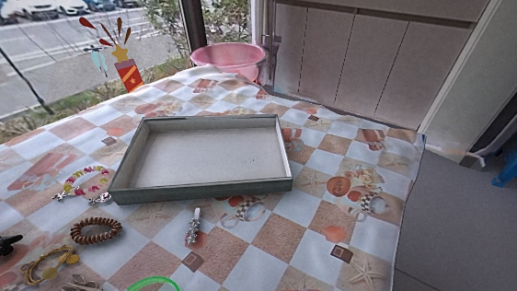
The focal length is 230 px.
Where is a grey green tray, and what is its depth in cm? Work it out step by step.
Pixel: (235, 158)
Opposite edges: (120, 162), (285, 148)
Apparent size = √((285 − 120)² + (162 − 148)²) = 166 px
True size ≈ 31.5 cm
Distance = focal length × true size ÷ apparent size = 230 × 31.5 ÷ 166 = 43.6 cm
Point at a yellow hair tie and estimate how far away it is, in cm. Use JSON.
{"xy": [47, 275], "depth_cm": 27.9}
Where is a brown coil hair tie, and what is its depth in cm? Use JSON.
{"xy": [115, 226], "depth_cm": 33.1}
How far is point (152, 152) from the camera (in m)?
0.470
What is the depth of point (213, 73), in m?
0.814
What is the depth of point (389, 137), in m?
0.549
